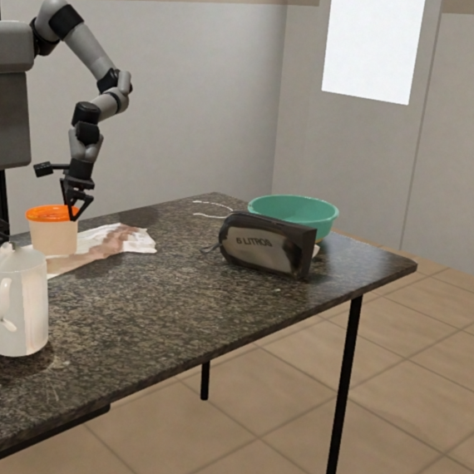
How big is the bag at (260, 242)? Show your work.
Actual span ≈ 24.6 cm
Edges: (218, 232), (312, 256)
Span in the image = √((312 - 218)² + (256 - 232)²) = 97 px
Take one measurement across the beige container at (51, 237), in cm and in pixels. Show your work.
Actual span ≈ 11.1 cm
Edges: (31, 237), (77, 237)
Span in the image = 77 - 31 = 46 px
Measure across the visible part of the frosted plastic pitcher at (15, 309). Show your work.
Actual span ≈ 22.7 cm
Edges: (11, 241), (18, 355)
Span in the image = √((18 - 11)² + (355 - 241)²) = 114 px
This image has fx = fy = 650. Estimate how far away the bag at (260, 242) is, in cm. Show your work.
Depth = focal length × actual span / span in the image = 650 × 24.6 / 97 = 164.8 cm
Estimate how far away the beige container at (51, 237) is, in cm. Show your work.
Depth = focal length × actual span / span in the image = 650 × 11.1 / 46 = 156.8 cm
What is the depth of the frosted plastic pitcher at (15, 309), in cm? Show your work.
Depth = focal length × actual span / span in the image = 650 × 22.7 / 114 = 129.4 cm
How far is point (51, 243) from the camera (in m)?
1.583
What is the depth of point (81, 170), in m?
1.541
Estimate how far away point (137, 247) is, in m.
1.752
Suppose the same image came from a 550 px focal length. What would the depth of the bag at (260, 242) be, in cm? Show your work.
Depth = focal length × actual span / span in the image = 550 × 24.6 / 97 = 139.5 cm
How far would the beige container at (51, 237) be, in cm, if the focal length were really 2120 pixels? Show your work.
Depth = focal length × actual span / span in the image = 2120 × 11.1 / 46 = 511.6 cm
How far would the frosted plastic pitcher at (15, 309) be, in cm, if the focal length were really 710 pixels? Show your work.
Depth = focal length × actual span / span in the image = 710 × 22.7 / 114 = 141.4 cm
